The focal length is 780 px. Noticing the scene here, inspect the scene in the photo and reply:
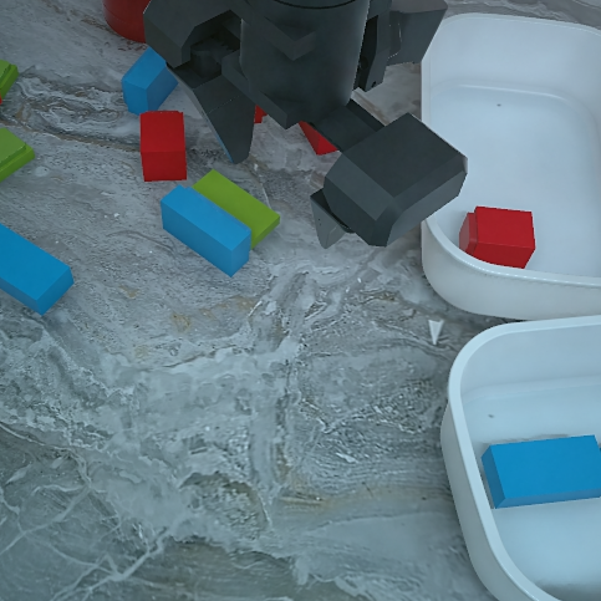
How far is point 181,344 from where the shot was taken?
50.3cm

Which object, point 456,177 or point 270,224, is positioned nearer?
point 456,177

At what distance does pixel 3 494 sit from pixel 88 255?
172 millimetres

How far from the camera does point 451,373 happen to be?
0.432 m

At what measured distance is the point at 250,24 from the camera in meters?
0.343

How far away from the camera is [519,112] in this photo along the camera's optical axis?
64.2cm

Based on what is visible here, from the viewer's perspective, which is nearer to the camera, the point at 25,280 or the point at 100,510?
the point at 100,510

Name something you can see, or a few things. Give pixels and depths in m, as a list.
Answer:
- green toy brick (6, 147): 0.561 m
- blue toy brick (179, 218): 0.525 m
- red block (164, 151): 0.550 m

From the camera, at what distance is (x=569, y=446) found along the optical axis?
46.0 cm

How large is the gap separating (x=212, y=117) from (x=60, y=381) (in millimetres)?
189

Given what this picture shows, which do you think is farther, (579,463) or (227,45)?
(579,463)

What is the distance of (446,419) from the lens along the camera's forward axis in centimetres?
45.4

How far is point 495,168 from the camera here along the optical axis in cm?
60.6

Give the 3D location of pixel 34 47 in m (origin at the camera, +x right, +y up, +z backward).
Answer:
(-0.221, 0.210, -0.641)

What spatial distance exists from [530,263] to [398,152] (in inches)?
9.33

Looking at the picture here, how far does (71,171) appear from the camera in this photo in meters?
0.573

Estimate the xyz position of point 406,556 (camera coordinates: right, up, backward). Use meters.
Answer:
(0.060, -0.145, -0.444)

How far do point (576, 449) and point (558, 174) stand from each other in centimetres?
23.9
